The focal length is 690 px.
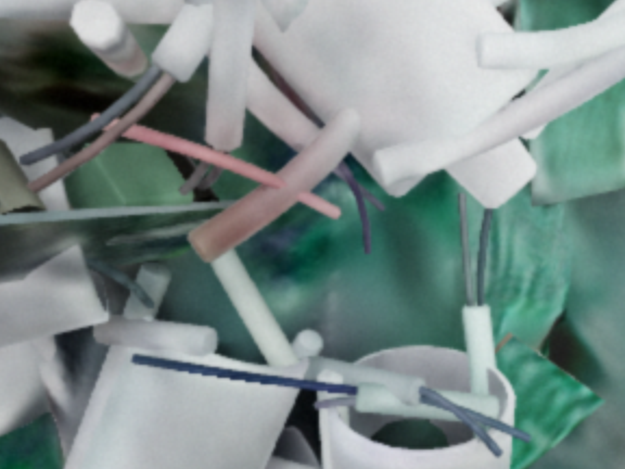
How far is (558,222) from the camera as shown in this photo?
5.28 inches

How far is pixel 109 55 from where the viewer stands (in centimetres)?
6.9

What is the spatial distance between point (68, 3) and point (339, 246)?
0.058 m

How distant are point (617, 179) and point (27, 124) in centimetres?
8.9

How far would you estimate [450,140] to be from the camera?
7.9 centimetres

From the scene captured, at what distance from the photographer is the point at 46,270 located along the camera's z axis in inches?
3.15

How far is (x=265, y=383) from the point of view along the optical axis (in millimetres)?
90

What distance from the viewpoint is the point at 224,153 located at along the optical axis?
82 millimetres

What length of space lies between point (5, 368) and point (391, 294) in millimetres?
60

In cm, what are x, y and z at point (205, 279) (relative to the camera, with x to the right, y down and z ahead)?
(-1.4, 0.6, 10.0)

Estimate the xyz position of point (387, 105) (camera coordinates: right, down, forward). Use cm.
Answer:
(0.9, -1.5, 8.1)

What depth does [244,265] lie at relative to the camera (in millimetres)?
100

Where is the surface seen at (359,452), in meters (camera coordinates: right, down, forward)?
(0.006, 0.029, 0.089)

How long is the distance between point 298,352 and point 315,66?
0.042 meters

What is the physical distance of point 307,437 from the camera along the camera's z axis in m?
0.119

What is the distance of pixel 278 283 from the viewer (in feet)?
0.335

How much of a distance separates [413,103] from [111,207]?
3.6cm

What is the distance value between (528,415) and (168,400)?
66mm
